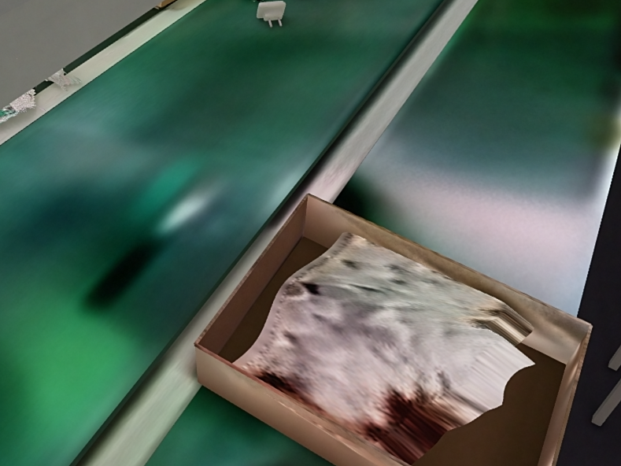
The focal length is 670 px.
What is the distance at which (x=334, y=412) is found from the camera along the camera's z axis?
1.956 ft

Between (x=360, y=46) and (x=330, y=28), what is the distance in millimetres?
77

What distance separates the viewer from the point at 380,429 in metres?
0.582

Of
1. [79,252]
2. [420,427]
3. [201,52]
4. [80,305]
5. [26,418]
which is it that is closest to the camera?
[420,427]

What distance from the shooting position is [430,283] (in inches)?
27.91

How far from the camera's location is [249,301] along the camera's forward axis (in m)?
0.723

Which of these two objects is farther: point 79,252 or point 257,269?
point 79,252

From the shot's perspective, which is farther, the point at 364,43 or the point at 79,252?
the point at 364,43

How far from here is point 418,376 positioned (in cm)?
59.7

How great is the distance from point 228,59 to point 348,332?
0.628 meters

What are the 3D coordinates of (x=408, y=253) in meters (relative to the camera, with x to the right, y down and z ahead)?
(0.110, 0.024, 0.749)

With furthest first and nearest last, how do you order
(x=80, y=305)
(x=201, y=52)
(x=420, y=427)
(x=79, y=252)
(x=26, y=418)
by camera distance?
1. (x=201, y=52)
2. (x=79, y=252)
3. (x=80, y=305)
4. (x=26, y=418)
5. (x=420, y=427)

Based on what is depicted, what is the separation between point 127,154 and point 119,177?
0.048 metres

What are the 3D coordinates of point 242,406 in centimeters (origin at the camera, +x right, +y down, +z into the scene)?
(-6.7, 16.9, 64.7)

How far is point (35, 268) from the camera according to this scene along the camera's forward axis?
0.761m

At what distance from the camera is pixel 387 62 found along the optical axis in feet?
3.760

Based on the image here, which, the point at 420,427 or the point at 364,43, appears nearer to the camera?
the point at 420,427

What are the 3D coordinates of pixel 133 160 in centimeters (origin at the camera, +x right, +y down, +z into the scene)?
(-23.9, -9.8, 90.8)

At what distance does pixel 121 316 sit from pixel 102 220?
15.4 centimetres

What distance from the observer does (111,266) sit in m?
0.771

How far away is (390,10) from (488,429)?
882mm

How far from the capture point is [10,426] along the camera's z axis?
24.51 inches

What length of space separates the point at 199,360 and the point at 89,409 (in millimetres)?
117
